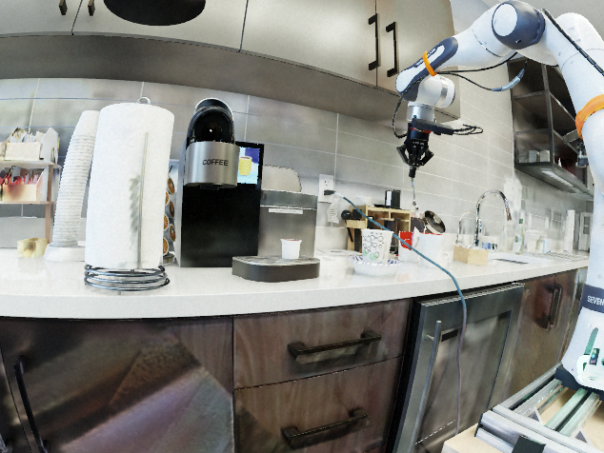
What's the depth to the storage rack @ (17, 153)? (Unit: cm) Digits only.
63.9
what is distance of the coffee maker @ (221, 193) to the camera
(Unit: cm) Digits only.
80.2
Which one is less deep in the scene, the cabinet drawer @ (324, 346) or the spot at (445, 150)?
cabinet drawer @ (324, 346)
From this vantage point, how far off is the drip tray @ (278, 273)? (Unit: cm) Digits only.
67.9
Which is the far one, the spot at (583, 22) or the spot at (59, 122)?
spot at (59, 122)
Checking: how far is the spot at (355, 322) from my camera right now? (Unit: cm) Digits only.
70.5
Looking at this photo, what's the depth of the spot at (452, 246)? (Unit: cm) Digits only.
172.4
